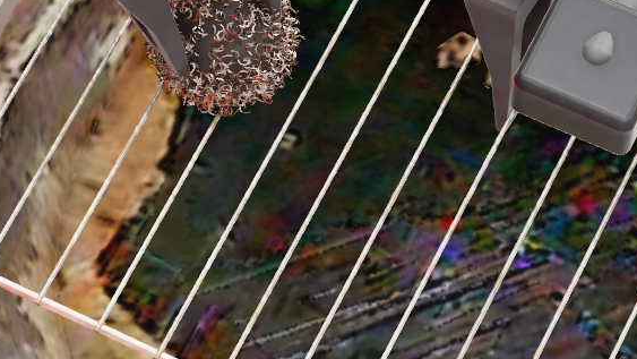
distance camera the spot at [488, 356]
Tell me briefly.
The range from the camera to the spot at [488, 356] is 1.24 m.
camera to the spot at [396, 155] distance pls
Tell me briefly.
The spot at [396, 155] has a depth from the camera of 1.27 m.
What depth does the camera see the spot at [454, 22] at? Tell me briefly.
From the viewpoint of this photo, the spot at [454, 22] is 1.31 m away.
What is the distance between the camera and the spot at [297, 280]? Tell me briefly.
The estimated depth of the spot at [297, 280] from the camera is 1.25 m.
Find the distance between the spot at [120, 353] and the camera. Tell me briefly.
From the viewpoint of this photo, the spot at [120, 353] is 1.24 m away.
